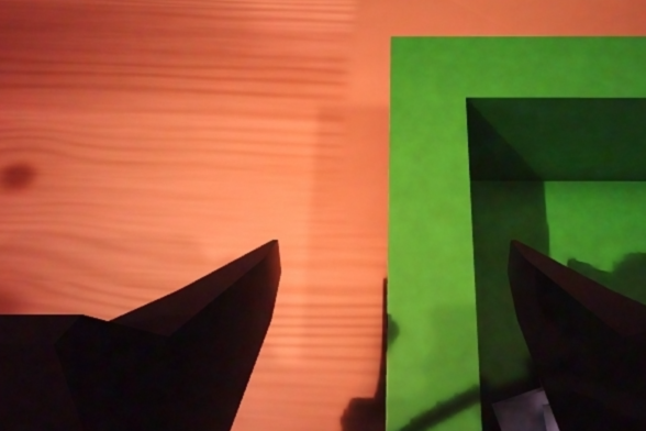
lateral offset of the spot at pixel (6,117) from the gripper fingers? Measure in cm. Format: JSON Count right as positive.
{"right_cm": -16.7}
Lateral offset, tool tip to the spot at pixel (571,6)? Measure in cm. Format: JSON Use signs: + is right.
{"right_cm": 8.3}
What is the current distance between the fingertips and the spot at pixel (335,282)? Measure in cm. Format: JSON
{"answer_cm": 5.6}
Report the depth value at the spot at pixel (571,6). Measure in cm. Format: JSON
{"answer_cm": 23.6}
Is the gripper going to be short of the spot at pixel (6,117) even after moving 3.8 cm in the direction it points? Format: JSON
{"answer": true}
